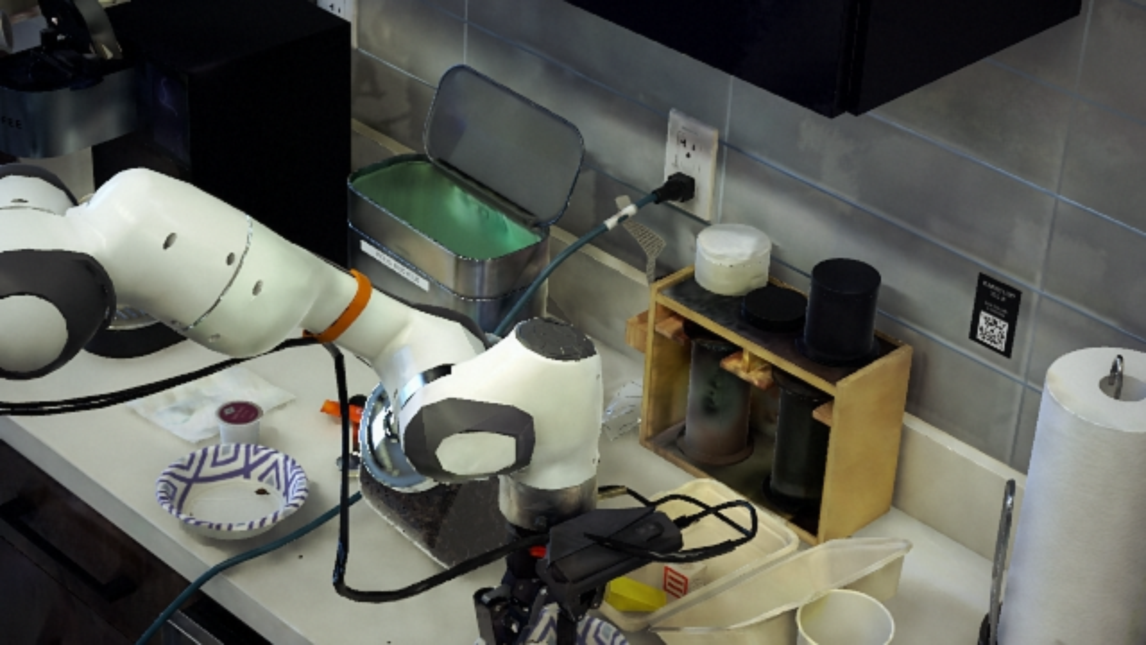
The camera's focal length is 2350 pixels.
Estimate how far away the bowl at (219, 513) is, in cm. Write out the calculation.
True size ≈ 15.1 cm
Opposite edges: (156, 491), (307, 491)
Size in pixels = 307 - 156 = 151 px
Distance from the camera = focal length × true size / size in pixels = 2350 × 15.1 / 151 = 235.0 cm
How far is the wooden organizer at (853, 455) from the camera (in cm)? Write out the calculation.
True size ≈ 28.2 cm
Opposite edges: (644, 366), (896, 456)
Size in pixels = √((896 - 644)² + (456 - 366)²) = 268 px
Distance from the camera = focal length × true size / size in pixels = 2350 × 28.2 / 268 = 247.3 cm
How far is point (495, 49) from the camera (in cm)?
270.3
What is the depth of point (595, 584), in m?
2.023
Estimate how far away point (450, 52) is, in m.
2.763
